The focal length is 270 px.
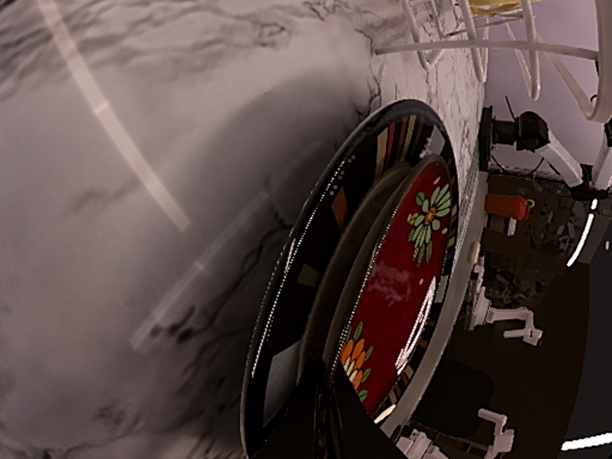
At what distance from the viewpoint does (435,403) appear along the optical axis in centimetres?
124.5

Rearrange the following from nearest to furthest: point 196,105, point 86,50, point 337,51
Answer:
point 86,50, point 196,105, point 337,51

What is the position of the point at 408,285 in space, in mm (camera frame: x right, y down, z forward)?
(68, 37, 164)

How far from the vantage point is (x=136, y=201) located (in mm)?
54

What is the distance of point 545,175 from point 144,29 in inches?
41.39

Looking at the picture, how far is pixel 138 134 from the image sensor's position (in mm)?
51

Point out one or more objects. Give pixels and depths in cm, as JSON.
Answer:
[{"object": "dark red plate", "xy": [402, 308], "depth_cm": 16.8}, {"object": "white wire dish rack", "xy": [531, 44], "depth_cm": 5.8}, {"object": "orange drinking bottle", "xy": [506, 202], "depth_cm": 73.3}]

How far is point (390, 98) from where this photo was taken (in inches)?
5.35

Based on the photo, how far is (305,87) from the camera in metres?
0.09

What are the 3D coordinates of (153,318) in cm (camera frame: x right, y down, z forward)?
(-4.2, 2.4, 6.1)

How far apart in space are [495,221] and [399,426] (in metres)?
0.85

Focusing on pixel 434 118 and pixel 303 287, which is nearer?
pixel 303 287

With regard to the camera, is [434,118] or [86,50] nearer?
[86,50]

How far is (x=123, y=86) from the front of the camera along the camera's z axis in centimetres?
4.5

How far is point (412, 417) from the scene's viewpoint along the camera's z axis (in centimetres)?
123.2

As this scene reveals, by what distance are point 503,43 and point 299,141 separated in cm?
9.7

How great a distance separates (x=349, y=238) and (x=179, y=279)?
0.07 m

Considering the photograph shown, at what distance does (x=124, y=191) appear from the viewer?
0.170 feet
